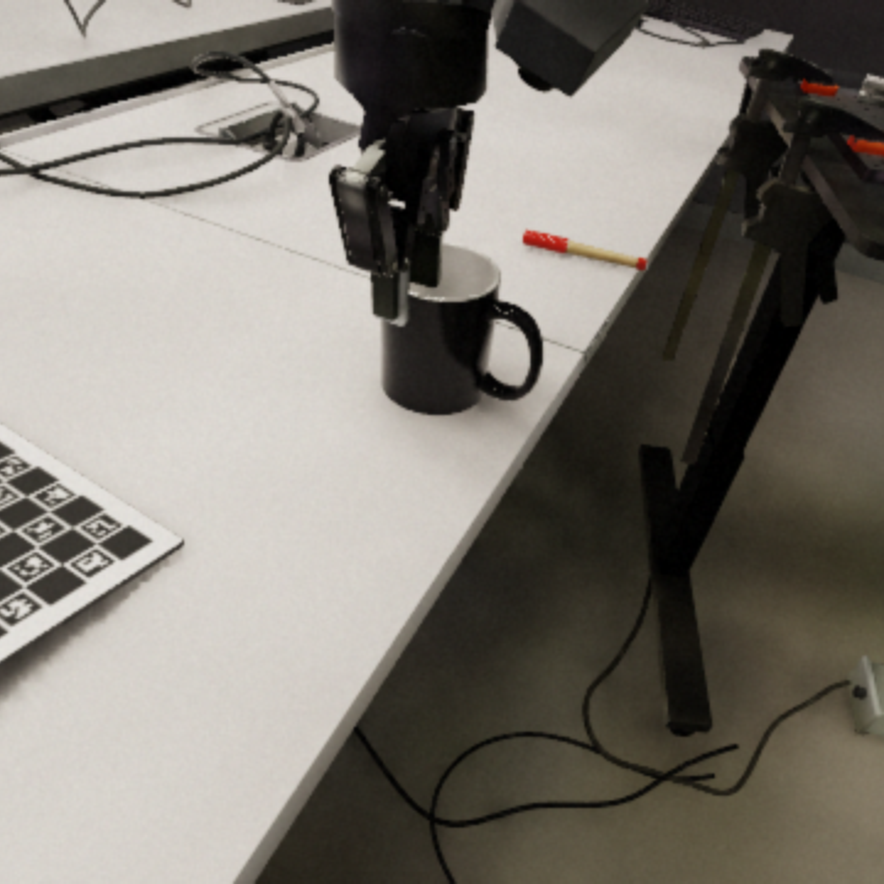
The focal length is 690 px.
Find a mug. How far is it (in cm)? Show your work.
Pixel: (433, 381)
Edges: (461, 245), (461, 411)
Size in pixels = 411 - 245 = 166 px
Physical size ≈ 12.0 cm
Distance from the camera = focal length × physical size / size in pixels = 690 × 12.0 / 166 = 49.9 cm
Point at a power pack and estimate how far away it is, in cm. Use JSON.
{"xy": [875, 705], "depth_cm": 112.3}
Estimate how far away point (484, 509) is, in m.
0.45
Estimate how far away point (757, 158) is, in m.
0.88
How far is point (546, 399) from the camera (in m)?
0.54
